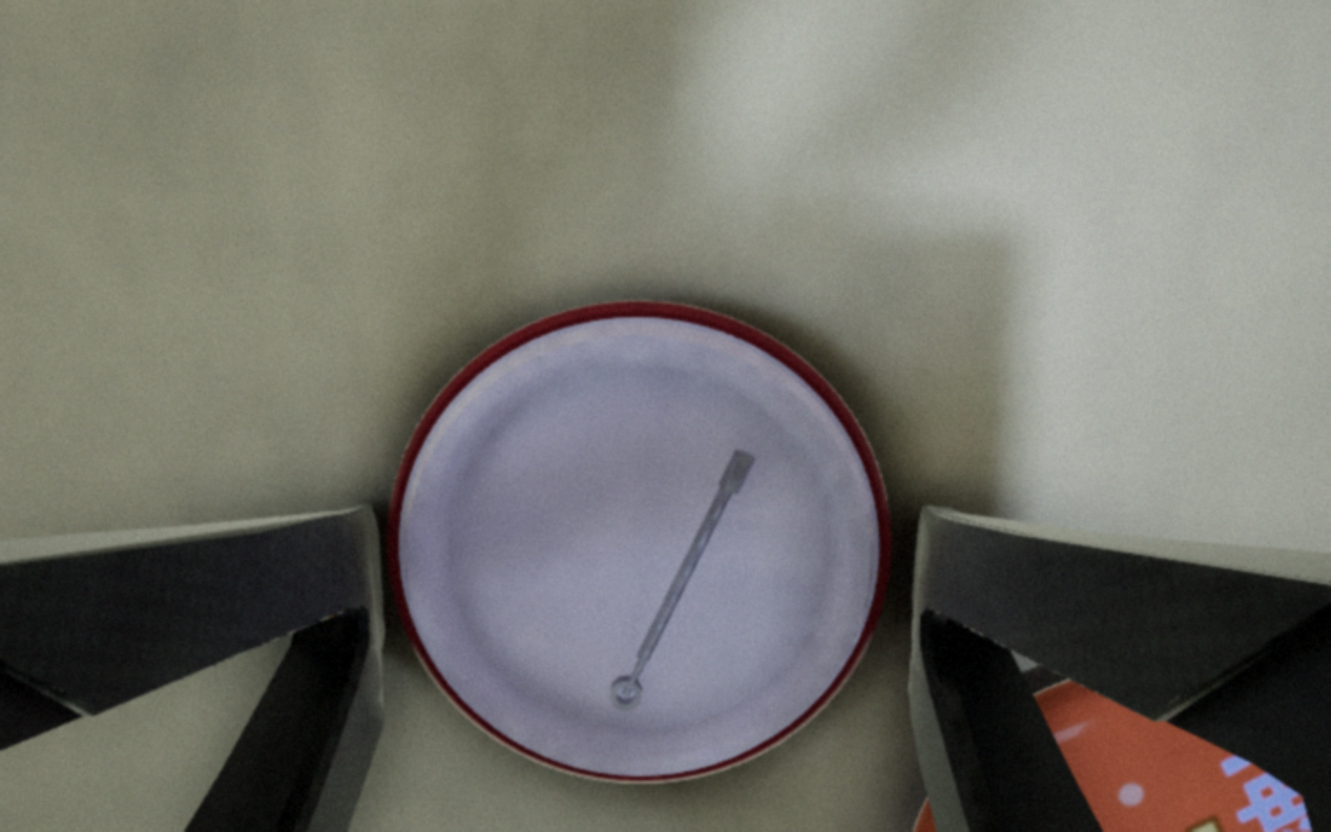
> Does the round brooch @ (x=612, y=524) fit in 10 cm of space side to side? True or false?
true
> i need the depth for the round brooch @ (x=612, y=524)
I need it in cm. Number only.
9.3
